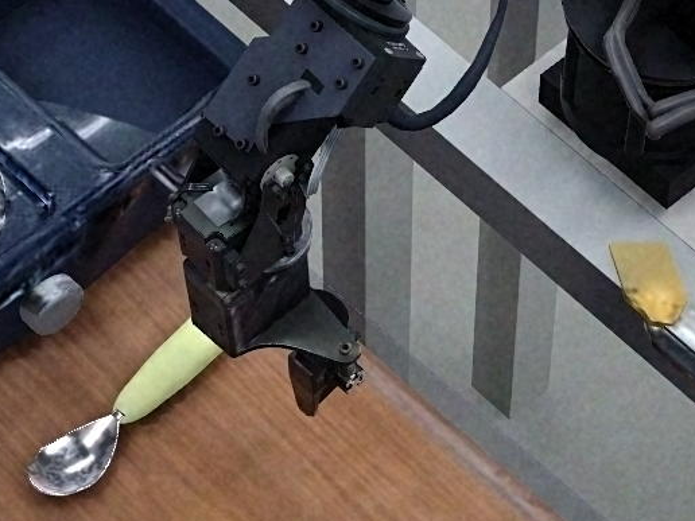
distance from the spoon seen at (47,470) to the point at (336,38) is roughly 1 foot
Relative to the camera, the spoon seen at (47,470) sits at a depth of 5 feet.
Checking the point at (555,38) against the point at (336,38), the one with less depth is the point at (336,38).
